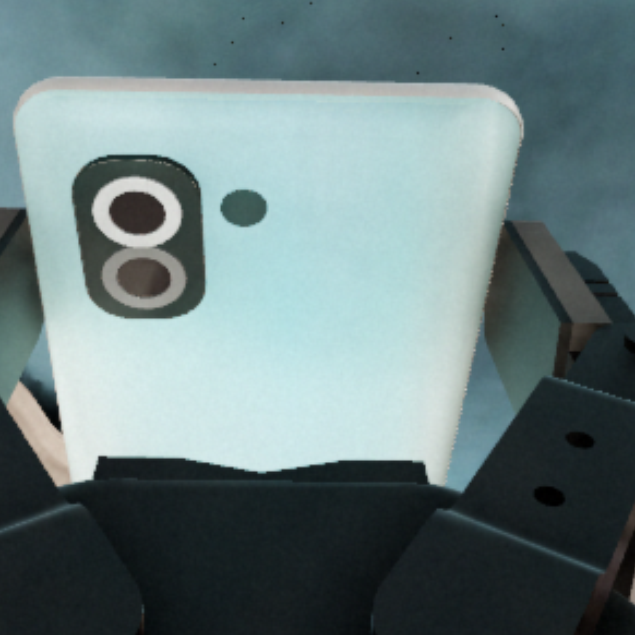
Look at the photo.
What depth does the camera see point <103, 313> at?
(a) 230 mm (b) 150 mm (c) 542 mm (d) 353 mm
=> b
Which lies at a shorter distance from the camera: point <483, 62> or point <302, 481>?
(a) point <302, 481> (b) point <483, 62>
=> a
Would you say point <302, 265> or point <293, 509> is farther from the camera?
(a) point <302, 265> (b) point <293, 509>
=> a
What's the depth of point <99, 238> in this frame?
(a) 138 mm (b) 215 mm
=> a
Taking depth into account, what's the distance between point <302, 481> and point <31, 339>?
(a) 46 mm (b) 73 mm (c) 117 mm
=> b
